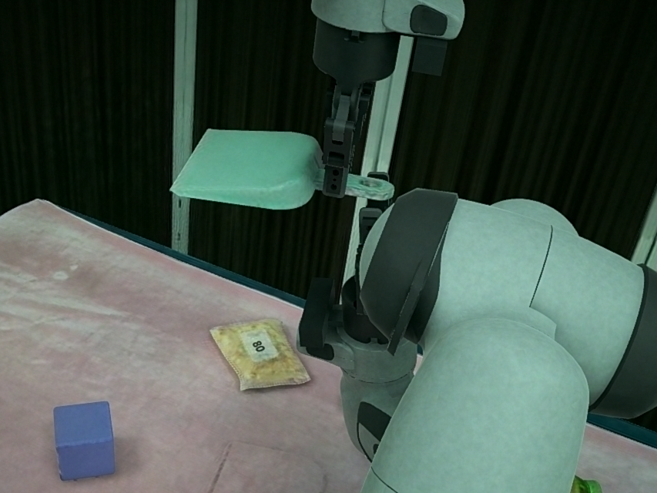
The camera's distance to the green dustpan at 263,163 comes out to 33 inches.
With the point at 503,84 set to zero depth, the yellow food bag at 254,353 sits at -10 inches.
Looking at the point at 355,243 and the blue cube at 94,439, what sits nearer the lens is the blue cube at 94,439.
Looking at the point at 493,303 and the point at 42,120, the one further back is the point at 42,120.
